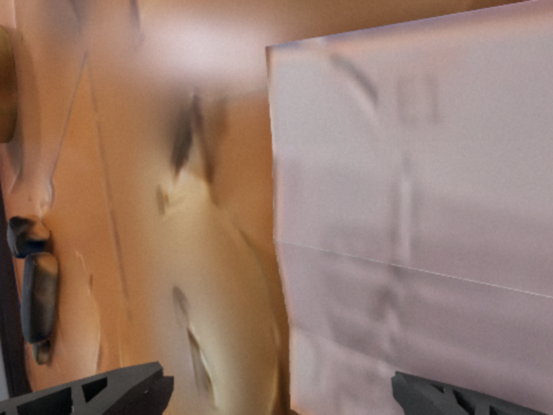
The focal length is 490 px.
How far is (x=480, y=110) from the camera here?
92mm

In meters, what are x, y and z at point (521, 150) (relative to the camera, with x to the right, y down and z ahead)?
(0.043, -0.010, 0.087)

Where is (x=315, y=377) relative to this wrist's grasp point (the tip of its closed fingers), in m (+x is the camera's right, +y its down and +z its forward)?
(0.010, 0.006, 0.021)

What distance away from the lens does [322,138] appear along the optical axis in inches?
4.86

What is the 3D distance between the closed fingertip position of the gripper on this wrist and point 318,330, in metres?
0.02

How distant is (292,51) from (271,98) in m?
0.01

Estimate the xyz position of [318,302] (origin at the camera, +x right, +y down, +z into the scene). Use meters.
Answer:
(0.011, 0.026, 0.134)

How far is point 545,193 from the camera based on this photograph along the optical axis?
84mm

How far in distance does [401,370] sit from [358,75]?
0.230 feet

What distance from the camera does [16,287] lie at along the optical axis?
43.1cm

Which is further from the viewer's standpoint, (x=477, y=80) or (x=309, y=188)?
(x=309, y=188)

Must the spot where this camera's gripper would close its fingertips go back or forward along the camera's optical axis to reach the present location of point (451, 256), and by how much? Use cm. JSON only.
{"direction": "back", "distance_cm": 2.1}

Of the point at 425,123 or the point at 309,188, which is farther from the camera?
the point at 309,188

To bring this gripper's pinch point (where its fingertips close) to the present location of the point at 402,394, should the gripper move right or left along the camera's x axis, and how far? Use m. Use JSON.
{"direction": "right", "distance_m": 0.027}

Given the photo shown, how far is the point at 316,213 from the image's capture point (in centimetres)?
12.7

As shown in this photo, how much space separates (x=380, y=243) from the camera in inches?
4.40

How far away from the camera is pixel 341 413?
133 millimetres

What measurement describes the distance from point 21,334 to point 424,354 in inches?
16.23

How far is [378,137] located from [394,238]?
2.3 cm

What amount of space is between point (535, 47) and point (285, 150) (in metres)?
0.07

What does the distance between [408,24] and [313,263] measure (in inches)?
2.46

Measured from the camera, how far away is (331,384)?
0.14 metres

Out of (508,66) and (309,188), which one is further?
(309,188)

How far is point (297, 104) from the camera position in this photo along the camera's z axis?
0.421 ft

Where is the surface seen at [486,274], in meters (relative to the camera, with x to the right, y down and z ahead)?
(0.040, 0.013, 0.093)
